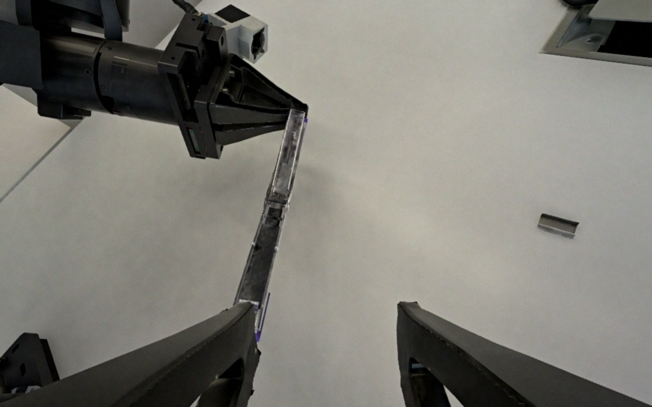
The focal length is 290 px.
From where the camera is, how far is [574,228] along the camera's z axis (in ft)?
0.655

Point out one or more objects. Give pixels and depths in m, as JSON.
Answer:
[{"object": "grey u-shaped channel", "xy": [563, 228], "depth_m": 0.202}]

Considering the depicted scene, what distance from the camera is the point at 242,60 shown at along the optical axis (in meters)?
0.243

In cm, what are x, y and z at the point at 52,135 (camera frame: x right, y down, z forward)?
(-56.8, -14.2, 60.5)

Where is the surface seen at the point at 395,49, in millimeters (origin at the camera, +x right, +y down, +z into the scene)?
(83, -184, 348)

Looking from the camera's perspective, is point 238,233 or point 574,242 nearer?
point 574,242

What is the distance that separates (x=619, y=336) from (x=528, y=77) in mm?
216

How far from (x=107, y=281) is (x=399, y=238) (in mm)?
341

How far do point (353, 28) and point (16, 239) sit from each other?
61.0 cm

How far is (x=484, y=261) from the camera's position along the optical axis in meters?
0.210

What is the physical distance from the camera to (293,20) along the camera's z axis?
0.465m

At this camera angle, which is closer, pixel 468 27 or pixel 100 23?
pixel 100 23

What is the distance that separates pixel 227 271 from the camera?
287 millimetres

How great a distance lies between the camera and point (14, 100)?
819 millimetres

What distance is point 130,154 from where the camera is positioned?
1.498 feet

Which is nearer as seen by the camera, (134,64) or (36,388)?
(134,64)

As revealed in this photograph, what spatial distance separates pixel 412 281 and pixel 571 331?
96 millimetres

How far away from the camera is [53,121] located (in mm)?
638
